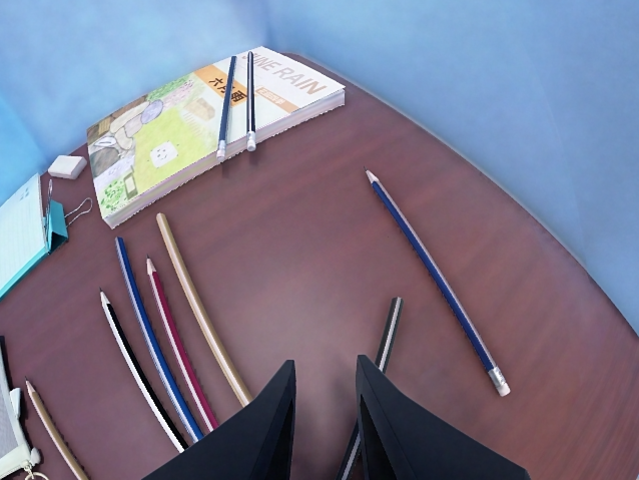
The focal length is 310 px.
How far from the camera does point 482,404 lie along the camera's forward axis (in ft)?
0.461

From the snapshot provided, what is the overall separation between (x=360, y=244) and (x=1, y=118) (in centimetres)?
38.0

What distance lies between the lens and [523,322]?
16.5 cm

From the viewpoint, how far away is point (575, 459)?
0.362ft

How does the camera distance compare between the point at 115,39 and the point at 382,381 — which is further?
the point at 115,39

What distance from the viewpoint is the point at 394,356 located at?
0.159m

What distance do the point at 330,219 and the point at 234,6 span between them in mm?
299

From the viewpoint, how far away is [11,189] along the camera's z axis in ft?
0.762

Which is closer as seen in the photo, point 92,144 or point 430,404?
point 430,404

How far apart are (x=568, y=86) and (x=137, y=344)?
0.315 meters

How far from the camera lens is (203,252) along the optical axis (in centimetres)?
19.5

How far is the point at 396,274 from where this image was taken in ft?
0.610

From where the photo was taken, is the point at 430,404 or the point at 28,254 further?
the point at 28,254

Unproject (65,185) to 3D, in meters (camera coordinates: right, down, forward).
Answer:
(-0.263, -0.056, 0.236)

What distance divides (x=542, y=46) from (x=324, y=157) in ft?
0.605

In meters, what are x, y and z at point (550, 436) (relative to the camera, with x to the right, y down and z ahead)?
(0.144, 0.122, 0.123)

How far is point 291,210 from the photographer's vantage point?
0.212 m
